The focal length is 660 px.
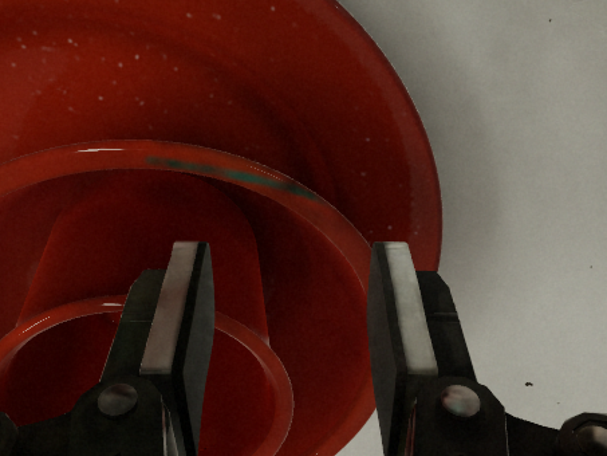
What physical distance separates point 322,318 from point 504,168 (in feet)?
0.32

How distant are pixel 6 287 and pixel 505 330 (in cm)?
22.6

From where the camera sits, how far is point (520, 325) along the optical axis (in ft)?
1.06

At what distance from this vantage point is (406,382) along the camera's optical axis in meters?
0.10

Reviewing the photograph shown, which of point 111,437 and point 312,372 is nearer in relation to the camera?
point 111,437

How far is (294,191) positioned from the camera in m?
0.18

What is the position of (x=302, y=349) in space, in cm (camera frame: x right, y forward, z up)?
(-0.1, 26.8, -4.9)

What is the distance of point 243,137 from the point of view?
0.799 ft

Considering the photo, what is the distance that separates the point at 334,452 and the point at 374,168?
0.354 feet

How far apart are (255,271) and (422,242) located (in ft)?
0.21

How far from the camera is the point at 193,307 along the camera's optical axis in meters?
0.11

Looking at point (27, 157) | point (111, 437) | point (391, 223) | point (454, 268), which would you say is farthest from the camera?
point (454, 268)

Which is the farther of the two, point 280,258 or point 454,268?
point 454,268

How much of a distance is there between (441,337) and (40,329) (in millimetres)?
108

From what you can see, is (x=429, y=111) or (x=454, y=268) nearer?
(x=429, y=111)

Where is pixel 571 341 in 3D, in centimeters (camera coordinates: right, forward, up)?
(13.4, 33.3, -5.7)

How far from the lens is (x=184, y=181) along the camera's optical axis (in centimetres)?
23.3

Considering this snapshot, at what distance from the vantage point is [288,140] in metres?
0.24

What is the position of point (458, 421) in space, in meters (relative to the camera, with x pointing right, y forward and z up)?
(0.021, 0.090, -0.026)

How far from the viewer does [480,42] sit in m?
0.24

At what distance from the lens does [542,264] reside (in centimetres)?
30.4

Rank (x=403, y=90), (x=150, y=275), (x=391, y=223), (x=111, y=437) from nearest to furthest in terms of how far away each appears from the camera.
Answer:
(x=111, y=437) → (x=150, y=275) → (x=403, y=90) → (x=391, y=223)

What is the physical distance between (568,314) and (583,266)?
29mm
